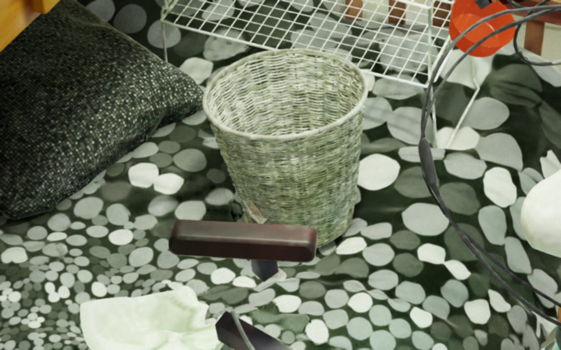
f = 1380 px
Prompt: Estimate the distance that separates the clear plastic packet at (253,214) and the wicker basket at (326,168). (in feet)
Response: Looks like 0.5 ft.

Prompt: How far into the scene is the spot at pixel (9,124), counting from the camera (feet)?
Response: It's about 8.2 ft away.

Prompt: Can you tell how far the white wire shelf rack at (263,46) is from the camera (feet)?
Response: It's about 8.5 ft away.

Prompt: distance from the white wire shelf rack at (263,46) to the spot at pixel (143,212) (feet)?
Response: Close to 1.3 ft.

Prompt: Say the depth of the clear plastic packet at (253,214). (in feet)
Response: Its depth is about 7.7 ft.

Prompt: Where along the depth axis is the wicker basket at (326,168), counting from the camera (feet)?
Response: The wicker basket at (326,168) sits about 7.5 ft away.

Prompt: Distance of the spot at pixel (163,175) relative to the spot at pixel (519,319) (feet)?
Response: Somewhere around 2.3 ft.

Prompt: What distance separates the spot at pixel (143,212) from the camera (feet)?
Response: The spot at pixel (143,212) sits about 8.3 ft away.

